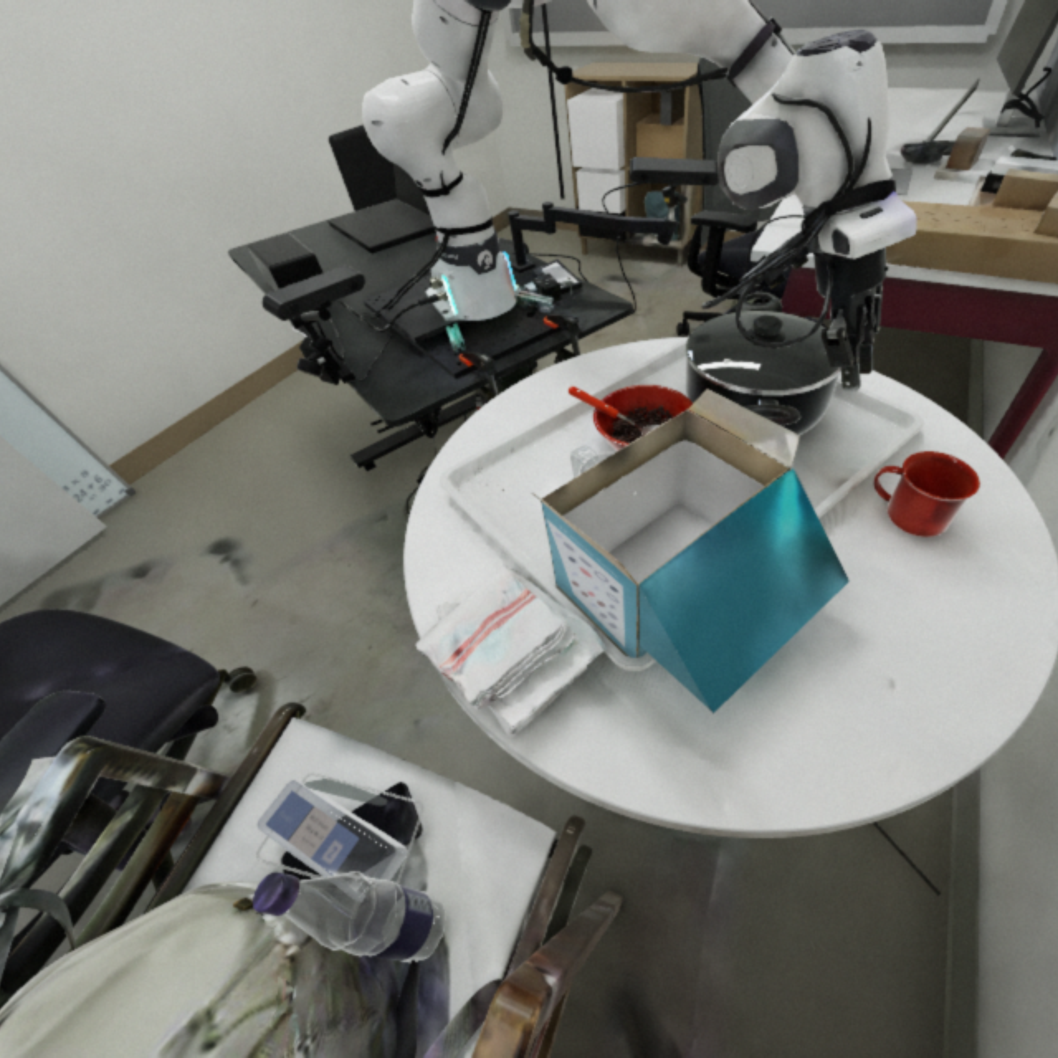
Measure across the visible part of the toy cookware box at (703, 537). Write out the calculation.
True size ~ 28.5 cm
Opposite edges: (618, 449), (796, 632)
Apparent size = sqrt((796 - 618)**2 + (632 - 449)**2) = 255 px
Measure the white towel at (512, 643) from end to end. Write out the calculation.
True size ~ 14.8 cm
Opposite edges: (460, 690), (557, 603)
Apparent size = sqrt((557 - 460)**2 + (690 - 603)**2) = 130 px
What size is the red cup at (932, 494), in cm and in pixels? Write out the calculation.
True size ~ 10.5 cm
Opposite edges: (913, 454), (948, 526)
Apparent size = sqrt((948 - 913)**2 + (526 - 454)**2) = 80 px
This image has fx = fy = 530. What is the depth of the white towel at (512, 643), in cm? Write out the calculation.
Distance = focal length * true size / apparent size = 530 * 14.8 / 130 = 60.3 cm
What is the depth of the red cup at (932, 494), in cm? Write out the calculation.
Distance = focal length * true size / apparent size = 530 * 10.5 / 80 = 69.6 cm
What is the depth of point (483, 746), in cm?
131.1
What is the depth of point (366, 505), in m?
1.904
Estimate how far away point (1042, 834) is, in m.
0.853
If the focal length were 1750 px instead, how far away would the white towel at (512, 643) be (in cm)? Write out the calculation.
Distance = focal length * true size / apparent size = 1750 * 14.8 / 130 = 199.2 cm
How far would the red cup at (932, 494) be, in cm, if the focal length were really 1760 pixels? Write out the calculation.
Distance = focal length * true size / apparent size = 1760 * 10.5 / 80 = 231.0 cm
